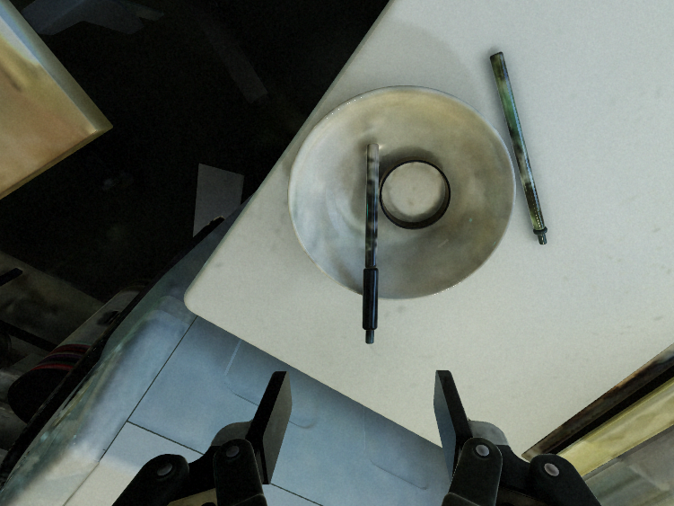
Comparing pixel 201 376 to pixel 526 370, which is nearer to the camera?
pixel 526 370

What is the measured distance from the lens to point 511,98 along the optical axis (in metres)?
0.211

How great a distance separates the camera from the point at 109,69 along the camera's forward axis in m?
1.114

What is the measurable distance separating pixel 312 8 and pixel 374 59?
0.975 metres

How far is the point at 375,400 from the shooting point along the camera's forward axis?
36.2 centimetres

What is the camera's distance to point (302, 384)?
1.571ft

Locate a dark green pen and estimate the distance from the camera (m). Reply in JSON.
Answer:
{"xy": [501, 77], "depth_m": 0.207}

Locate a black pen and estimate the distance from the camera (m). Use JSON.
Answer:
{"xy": [371, 173], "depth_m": 0.226}

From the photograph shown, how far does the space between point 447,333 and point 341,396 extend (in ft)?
0.806

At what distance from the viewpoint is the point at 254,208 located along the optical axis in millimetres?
271

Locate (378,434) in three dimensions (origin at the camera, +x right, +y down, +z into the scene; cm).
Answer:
(6.3, 25.7, 49.9)

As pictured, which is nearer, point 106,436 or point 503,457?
point 503,457

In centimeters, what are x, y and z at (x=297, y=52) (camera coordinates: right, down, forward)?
(-11.2, -61.2, 104.5)

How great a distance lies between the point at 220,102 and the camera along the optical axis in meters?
1.133

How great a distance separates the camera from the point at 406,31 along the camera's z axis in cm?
20.7

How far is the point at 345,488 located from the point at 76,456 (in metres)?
0.261

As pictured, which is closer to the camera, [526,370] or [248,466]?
[248,466]

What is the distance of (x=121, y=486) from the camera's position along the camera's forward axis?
309 millimetres

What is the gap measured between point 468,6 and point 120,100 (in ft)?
4.154
